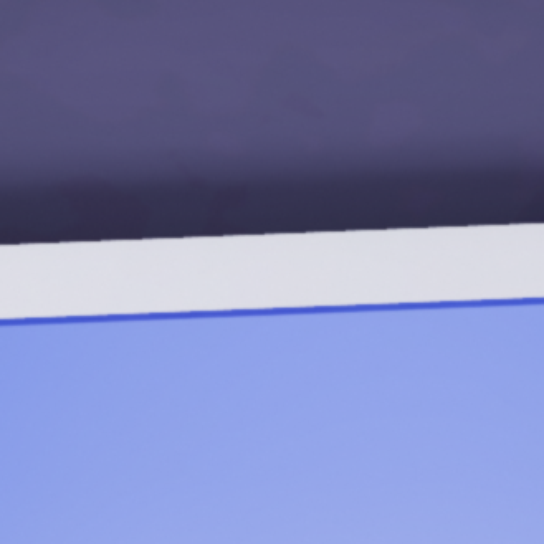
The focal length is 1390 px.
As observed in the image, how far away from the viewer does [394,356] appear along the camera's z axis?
4.38 inches

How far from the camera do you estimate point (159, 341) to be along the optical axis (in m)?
0.109

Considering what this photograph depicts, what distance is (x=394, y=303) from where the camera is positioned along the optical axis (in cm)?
10.8

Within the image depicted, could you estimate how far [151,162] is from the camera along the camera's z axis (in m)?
0.109

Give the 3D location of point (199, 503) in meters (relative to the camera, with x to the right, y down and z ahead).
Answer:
(-0.006, 0.020, 0.125)

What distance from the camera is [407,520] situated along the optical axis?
0.416 feet

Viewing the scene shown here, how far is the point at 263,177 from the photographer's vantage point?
0.111 meters

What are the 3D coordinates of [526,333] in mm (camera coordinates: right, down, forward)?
(20, 5, 110)

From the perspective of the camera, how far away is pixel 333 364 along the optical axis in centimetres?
11.2

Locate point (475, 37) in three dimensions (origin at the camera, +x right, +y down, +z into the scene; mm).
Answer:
(15, -17, 101)

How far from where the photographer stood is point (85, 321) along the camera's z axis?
10.8cm

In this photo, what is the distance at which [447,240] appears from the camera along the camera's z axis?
4.42 inches
